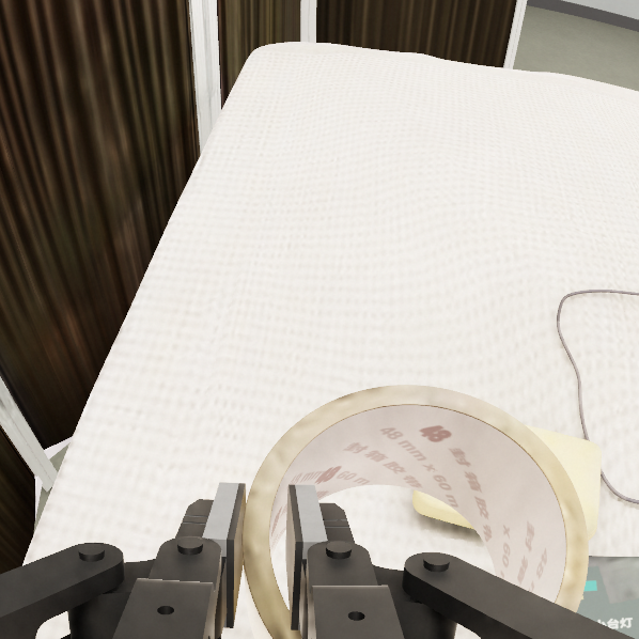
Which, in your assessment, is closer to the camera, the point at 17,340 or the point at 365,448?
the point at 365,448

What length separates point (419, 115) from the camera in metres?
0.670

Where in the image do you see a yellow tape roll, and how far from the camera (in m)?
[421,427], 0.174 m

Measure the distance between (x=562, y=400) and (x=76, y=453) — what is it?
33.8cm

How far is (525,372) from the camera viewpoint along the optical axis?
1.405ft

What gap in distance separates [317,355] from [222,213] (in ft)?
0.583

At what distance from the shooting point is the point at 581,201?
58.1cm

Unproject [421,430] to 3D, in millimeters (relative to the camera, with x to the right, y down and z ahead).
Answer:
(30, 32, 175)

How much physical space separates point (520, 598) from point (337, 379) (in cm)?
32.2

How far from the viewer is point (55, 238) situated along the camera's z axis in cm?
78.2

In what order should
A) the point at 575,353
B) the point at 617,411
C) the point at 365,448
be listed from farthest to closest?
the point at 575,353
the point at 617,411
the point at 365,448

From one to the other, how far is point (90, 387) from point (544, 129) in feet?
2.741

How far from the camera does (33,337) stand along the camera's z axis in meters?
0.851

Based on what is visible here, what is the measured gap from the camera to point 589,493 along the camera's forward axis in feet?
1.078

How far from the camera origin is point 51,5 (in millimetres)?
586

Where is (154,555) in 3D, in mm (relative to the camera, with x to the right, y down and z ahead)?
(-93, 136, 320)

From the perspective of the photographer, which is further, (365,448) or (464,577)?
(365,448)

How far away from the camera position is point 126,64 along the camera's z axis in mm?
738
